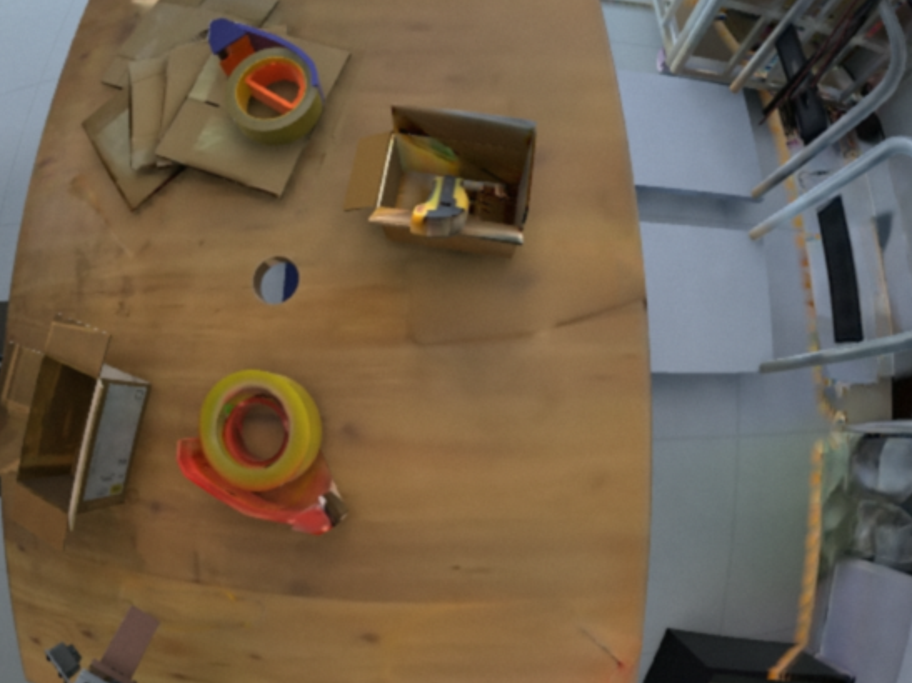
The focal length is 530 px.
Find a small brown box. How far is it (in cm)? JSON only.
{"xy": [461, 139], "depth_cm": 45.6}
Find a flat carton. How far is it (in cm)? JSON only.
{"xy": [150, 90], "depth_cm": 55.5}
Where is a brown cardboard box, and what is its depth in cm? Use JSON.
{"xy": [80, 400], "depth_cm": 50.9}
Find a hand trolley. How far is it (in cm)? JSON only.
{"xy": [726, 327], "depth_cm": 114.8}
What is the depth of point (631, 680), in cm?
44.8
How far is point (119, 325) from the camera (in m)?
0.54
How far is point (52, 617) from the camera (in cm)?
48.5
